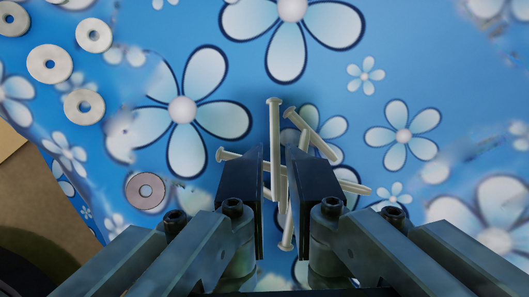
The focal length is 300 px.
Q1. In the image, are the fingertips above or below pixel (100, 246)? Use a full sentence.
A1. In the image, the fingertips are above pixel (100, 246).

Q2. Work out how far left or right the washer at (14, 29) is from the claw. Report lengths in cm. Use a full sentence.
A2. Lining my fingers up with the washer at (14, 29) takes a sideways move of 11.9 cm left.

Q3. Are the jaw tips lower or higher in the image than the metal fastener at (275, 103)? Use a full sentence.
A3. In the image, the jaw tips appear lower than the metal fastener at (275, 103).

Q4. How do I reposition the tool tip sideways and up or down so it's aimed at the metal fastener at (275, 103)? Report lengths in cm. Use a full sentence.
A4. For the TCP to aim directly at the metal fastener at (275, 103), the required in-plane correction is 0.1 cm right and 1.8 cm up.

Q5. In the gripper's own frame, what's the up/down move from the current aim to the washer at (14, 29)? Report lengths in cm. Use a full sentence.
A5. In the end effector frame, the vertical misalignment between the approach axis and the washer at (14, 29) is 5.1 cm up.

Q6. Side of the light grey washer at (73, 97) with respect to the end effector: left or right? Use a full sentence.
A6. Relative to the gripper, the light grey washer at (73, 97) is on the left.

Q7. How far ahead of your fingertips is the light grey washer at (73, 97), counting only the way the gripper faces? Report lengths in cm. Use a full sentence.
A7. The axial distance from the jaws to the light grey washer at (73, 97) is 1.2 cm.

